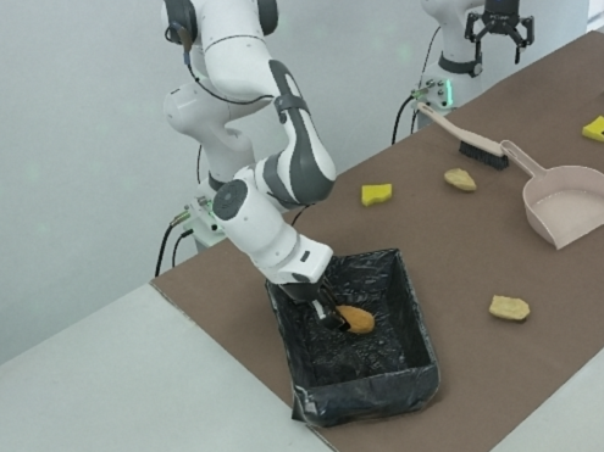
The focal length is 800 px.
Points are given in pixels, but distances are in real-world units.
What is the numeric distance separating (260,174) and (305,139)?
9.4 centimetres

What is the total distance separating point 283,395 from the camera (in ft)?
4.683

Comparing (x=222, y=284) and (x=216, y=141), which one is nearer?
(x=222, y=284)

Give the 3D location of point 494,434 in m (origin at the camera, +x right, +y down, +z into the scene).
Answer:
(0.320, 0.347, 1.302)

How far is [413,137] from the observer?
6.739ft

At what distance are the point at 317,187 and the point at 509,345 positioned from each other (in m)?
0.491

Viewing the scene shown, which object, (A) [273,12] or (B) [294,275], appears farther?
(A) [273,12]

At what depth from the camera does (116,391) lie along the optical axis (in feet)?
4.883

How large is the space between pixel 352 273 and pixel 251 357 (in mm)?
251

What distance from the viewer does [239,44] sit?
4.457ft

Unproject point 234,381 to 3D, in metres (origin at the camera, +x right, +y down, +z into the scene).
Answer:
(-0.122, 0.286, 1.470)

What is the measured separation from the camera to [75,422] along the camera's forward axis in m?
1.444

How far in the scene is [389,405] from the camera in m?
1.318

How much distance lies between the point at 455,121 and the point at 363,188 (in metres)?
0.398

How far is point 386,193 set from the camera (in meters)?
1.844

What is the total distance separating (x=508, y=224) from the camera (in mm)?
1727

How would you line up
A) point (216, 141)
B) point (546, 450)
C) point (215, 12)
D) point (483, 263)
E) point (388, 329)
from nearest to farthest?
1. point (546, 450)
2. point (215, 12)
3. point (388, 329)
4. point (483, 263)
5. point (216, 141)

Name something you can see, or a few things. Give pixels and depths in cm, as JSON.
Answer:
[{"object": "beige dustpan", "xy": [581, 197], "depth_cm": 176.6}, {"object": "brush", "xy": [488, 156], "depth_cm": 191.6}]
